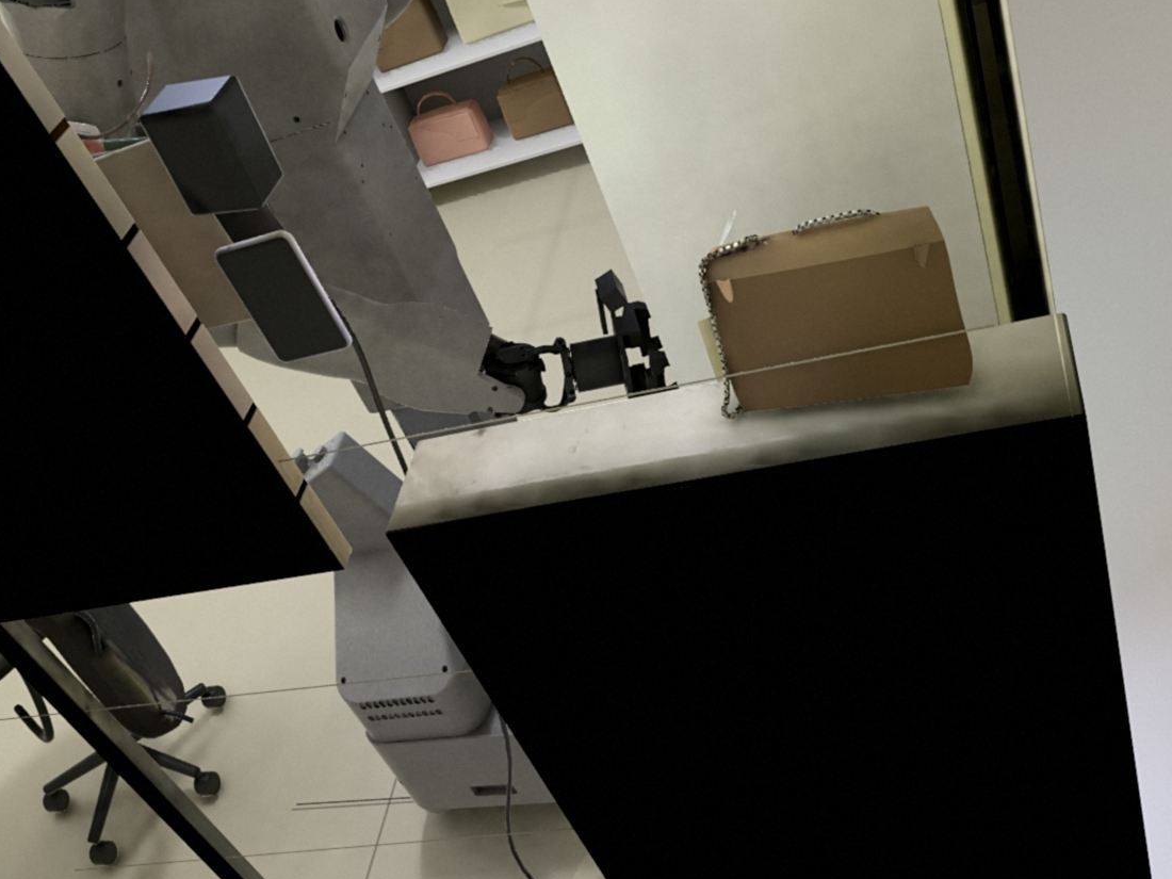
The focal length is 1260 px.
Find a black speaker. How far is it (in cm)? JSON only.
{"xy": [234, 176], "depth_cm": 100.4}
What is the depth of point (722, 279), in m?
1.06
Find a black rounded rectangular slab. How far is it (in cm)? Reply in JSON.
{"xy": [278, 314], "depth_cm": 110.3}
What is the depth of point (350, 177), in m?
1.49
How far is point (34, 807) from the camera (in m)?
2.67
